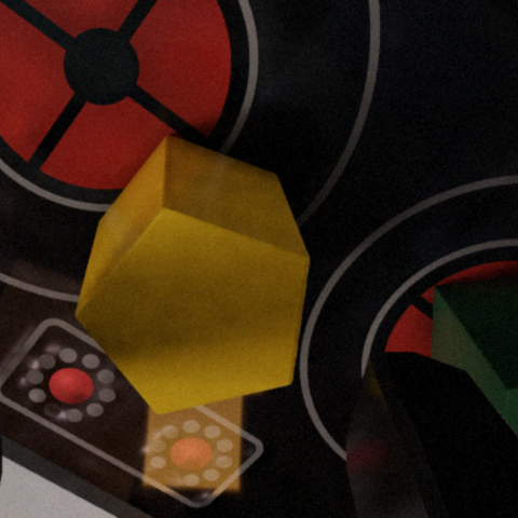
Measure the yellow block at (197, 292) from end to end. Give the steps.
Physical size ≈ 5.1 cm
Edge pixels: (166, 413), (233, 158)
Apparent size = √((233 - 166)² + (413 - 158)²) = 264 px
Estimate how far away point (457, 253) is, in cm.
14.9
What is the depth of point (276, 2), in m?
0.126
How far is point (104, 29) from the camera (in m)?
0.128
